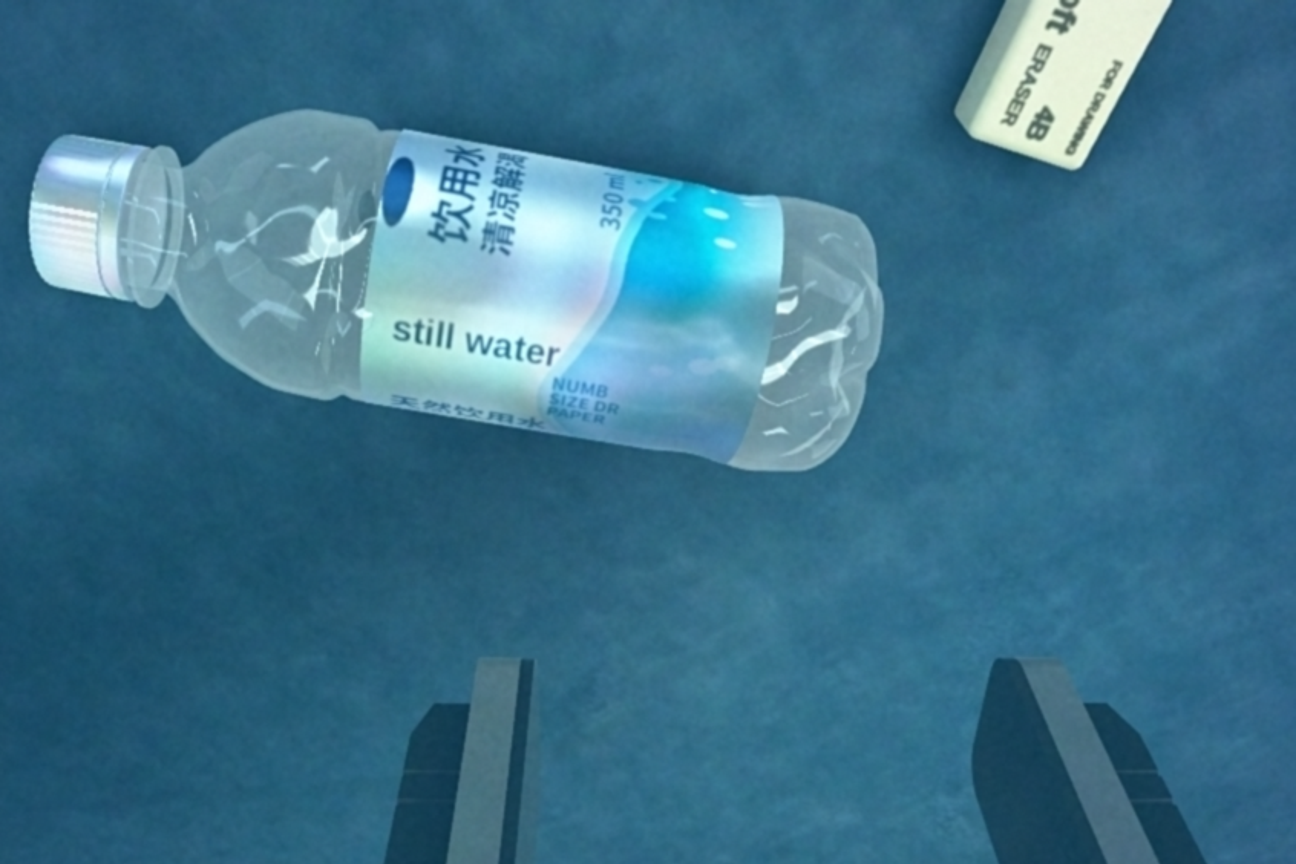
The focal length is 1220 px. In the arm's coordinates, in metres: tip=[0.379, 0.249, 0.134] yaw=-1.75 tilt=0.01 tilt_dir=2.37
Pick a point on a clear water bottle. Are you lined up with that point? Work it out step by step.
Clear water bottle: at (708, 316)
Going straight down, the gripper lands at: (710, 342)
Offset right in the picture: about -0.001 m
Offset up in the picture: about 0.004 m
Picture right, in the arm's axes = (cos(yaw), sin(yaw)) = (cos(-1.75), sin(-1.75)) = (-0.178, -0.984)
Picture up, in the arm's axes = (-sin(yaw), cos(yaw)) = (0.984, -0.178)
Move = offset right * picture right + offset up * picture up = -0.001 * (-0.178, -0.984) + 0.004 * (0.984, -0.178) = (0.004, 0.000) m
New position = tip + move = (0.379, 0.249) + (0.004, 0.000) = (0.383, 0.249) m
Length of the move = sqrt(0.004^2 + 0.000^2) = 0.004 m
Lined up (within 0.02 m)? 0.004 < 0.02, so yes
